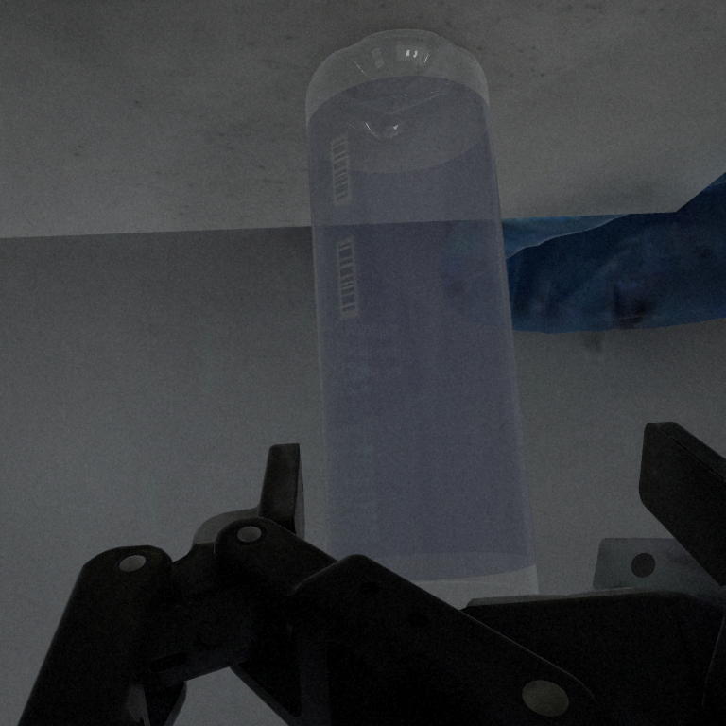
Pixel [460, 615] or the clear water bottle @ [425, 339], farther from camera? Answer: The clear water bottle @ [425, 339].
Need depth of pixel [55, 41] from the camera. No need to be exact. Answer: Roughly 9 inches.
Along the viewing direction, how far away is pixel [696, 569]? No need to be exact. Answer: Roughly 12 inches.
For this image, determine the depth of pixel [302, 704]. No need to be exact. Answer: Roughly 4 inches.
